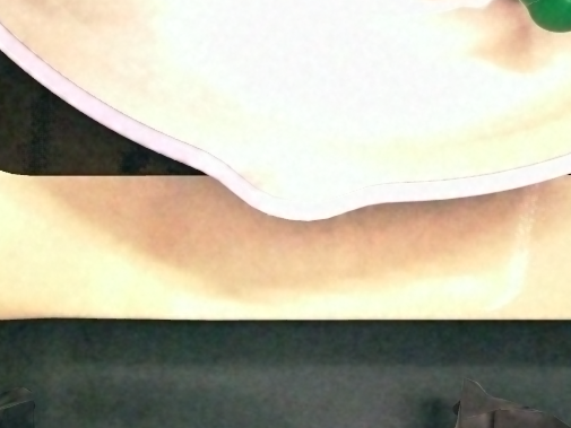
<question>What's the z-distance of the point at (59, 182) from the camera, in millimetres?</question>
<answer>From the lens, the point at (59, 182) is about 123 millimetres away.</answer>
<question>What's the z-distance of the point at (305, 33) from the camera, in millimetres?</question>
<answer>From the lens, the point at (305, 33) is about 120 millimetres away.</answer>
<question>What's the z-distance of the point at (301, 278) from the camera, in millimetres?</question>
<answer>From the lens, the point at (301, 278) is about 125 millimetres away.</answer>
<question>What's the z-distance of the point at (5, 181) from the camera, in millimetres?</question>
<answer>From the lens, the point at (5, 181) is about 123 millimetres away.</answer>
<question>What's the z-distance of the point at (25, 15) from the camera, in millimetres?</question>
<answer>From the lens, the point at (25, 15) is about 104 millimetres away.</answer>
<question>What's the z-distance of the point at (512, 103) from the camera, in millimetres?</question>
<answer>From the lens, the point at (512, 103) is about 119 millimetres away.</answer>
